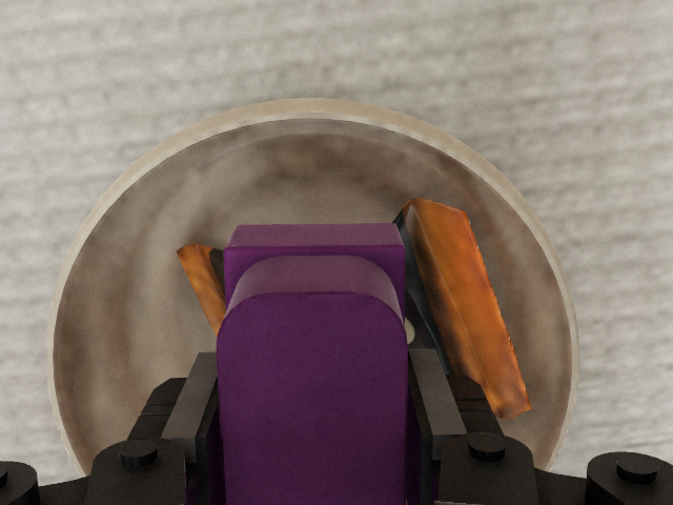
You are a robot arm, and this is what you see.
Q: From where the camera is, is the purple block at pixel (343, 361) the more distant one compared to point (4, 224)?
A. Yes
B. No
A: B.
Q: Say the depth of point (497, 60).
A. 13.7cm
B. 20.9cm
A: B.
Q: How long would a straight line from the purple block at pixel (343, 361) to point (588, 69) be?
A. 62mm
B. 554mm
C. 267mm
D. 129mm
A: D.
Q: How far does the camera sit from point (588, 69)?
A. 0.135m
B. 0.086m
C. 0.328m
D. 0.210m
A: D.
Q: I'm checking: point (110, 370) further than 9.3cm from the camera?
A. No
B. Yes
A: B.
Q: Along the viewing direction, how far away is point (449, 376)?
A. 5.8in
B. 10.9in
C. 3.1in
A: A.
